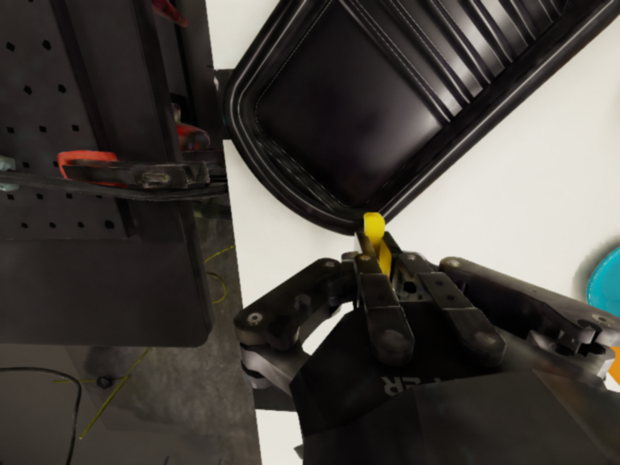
Input: Tell me the distance from the viewpoint to the spot at pixel x=182, y=92.
Output: around 33.5 in
Input: How far is the spot at pixel x=224, y=345 located from the spot at pixel x=47, y=152?
Output: around 53.0 in
Input: What is the true 3D distance from the spot at pixel x=46, y=24 to the spot at pixel x=165, y=157?
Output: around 3.9 in
Input: Figure out whether the spot at pixel x=47, y=152 or the spot at pixel x=46, y=24 is nearer the camera.
Output: the spot at pixel x=46, y=24
Input: How far from the camera would you say the spot at pixel x=165, y=157 is?
Output: around 8.0 in
Input: Guess how far the spot at pixel x=222, y=25 is from the lens.
Output: around 7.1 in
Input: For the log: distance between the spot at pixel x=219, y=274 and the spot at pixel x=222, y=25?
Output: around 43.4 in
Input: Checking: how far is the spot at pixel x=219, y=274 from my camera right now?
Output: around 45.9 in
